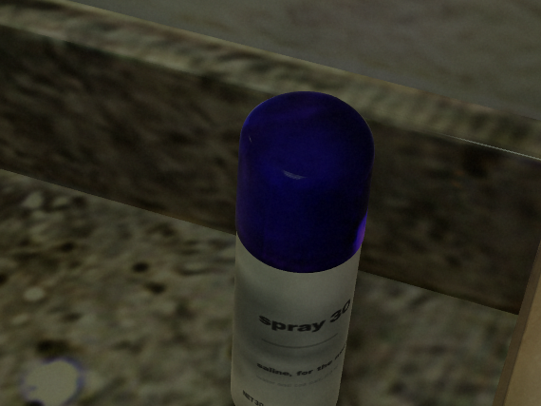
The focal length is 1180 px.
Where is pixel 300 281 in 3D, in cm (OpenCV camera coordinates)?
(0.8, 2.2, 32.4)

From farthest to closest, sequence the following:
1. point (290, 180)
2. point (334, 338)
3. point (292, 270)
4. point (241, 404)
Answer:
point (241, 404), point (334, 338), point (292, 270), point (290, 180)

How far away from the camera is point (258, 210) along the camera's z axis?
0.310m

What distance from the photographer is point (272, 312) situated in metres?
0.336

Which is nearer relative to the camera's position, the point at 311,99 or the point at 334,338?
the point at 311,99

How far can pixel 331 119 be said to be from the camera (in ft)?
1.020

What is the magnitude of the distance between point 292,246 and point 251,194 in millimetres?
18

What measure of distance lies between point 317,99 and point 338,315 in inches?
2.61

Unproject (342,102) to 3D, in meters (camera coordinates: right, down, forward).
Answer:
(0.019, -0.027, 0.316)

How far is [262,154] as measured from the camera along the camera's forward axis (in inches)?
11.83

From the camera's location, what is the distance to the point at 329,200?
0.989ft

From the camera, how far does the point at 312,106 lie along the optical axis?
0.313m

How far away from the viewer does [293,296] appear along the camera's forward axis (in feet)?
1.077

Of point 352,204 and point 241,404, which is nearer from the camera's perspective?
point 352,204

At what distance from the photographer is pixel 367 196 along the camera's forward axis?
0.315m
